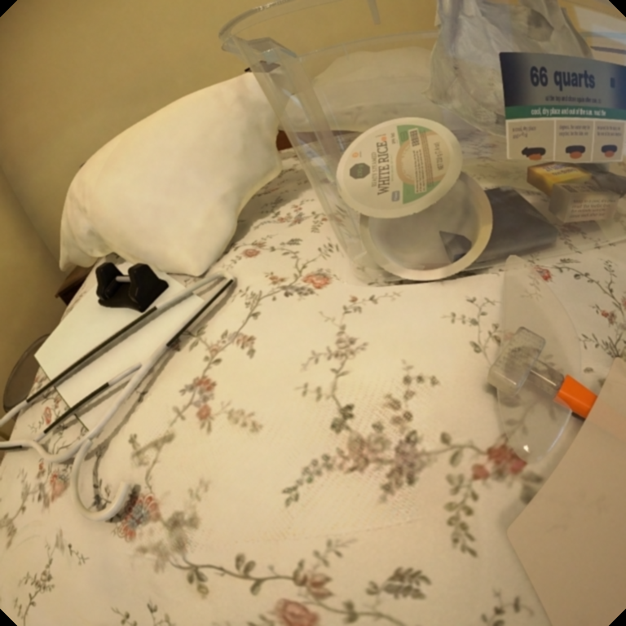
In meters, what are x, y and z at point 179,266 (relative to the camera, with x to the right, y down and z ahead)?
(-0.179, -0.062, 0.367)

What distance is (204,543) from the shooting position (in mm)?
127

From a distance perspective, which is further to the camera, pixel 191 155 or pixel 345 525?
pixel 191 155

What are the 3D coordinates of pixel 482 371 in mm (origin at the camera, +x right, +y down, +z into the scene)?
(113, 39, 174)

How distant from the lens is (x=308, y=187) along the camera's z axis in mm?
520

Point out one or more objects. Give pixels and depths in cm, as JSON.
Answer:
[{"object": "white hangers", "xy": [118, 501], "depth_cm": 13.5}, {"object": "white pillow", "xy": [168, 182], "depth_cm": 34.1}, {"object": "round tub", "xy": [435, 272], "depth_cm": 25.0}]

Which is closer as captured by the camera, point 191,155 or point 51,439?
point 51,439

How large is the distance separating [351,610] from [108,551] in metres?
0.16

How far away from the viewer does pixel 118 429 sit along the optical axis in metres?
0.20

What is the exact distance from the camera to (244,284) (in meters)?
0.30

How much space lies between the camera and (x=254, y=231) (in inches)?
15.87

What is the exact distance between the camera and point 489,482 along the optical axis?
0.12m

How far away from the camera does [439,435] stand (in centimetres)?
14.7

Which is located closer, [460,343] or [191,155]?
[460,343]

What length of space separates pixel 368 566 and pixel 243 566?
0.07 m

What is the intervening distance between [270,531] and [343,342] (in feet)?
0.48

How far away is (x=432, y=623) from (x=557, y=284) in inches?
10.92

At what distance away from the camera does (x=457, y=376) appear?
0.567ft
